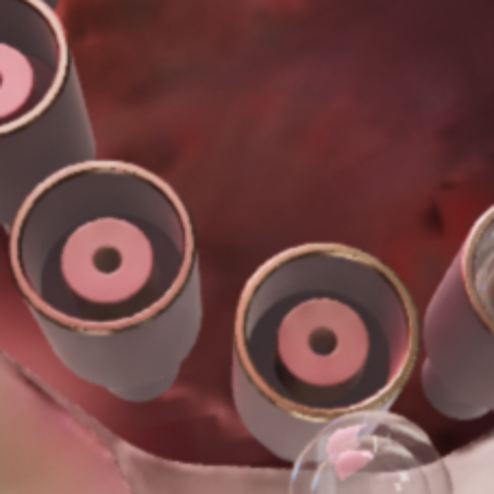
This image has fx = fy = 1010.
What would you say the width of the holder cup @ (107, 288) is? Answer: 0.038 m.
Find the depth of the holder cup @ (107, 288). Answer: 0.218 m.
